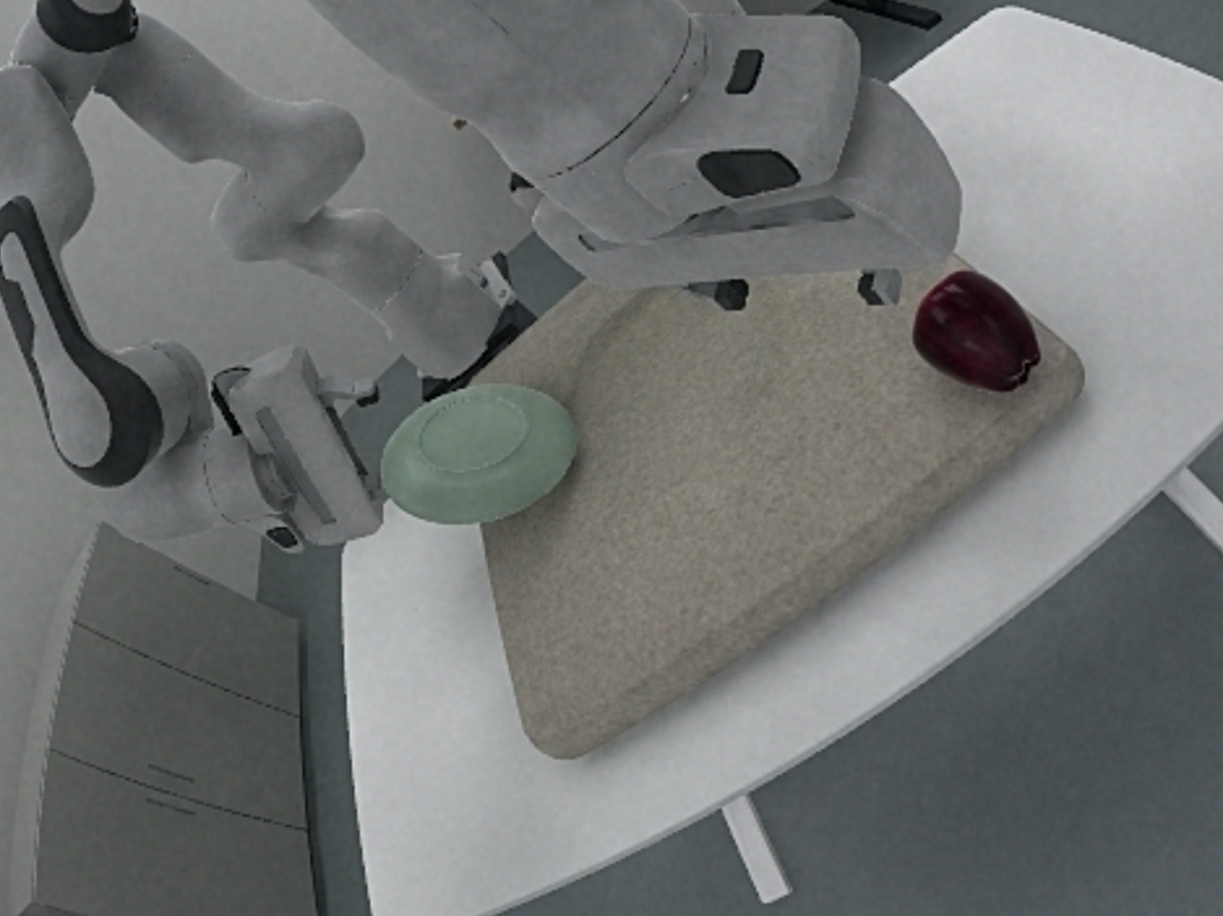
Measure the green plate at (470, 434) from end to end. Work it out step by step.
Real size ≈ 17.7 cm
Edges: (383, 486), (573, 422)
Size in pixels = √((573 - 383)² + (486 - 422)²) = 200 px
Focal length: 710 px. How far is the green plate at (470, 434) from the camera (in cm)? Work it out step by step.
Distance from the camera = focal length · real size / size in pixels = 710 · 17.7 / 200 = 62.8 cm
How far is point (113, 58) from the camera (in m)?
0.487
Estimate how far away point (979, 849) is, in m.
0.859
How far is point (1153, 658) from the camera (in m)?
0.866
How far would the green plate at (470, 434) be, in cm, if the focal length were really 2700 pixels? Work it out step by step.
Distance from the camera = focal length · real size / size in pixels = 2700 · 17.7 / 200 = 238.9 cm
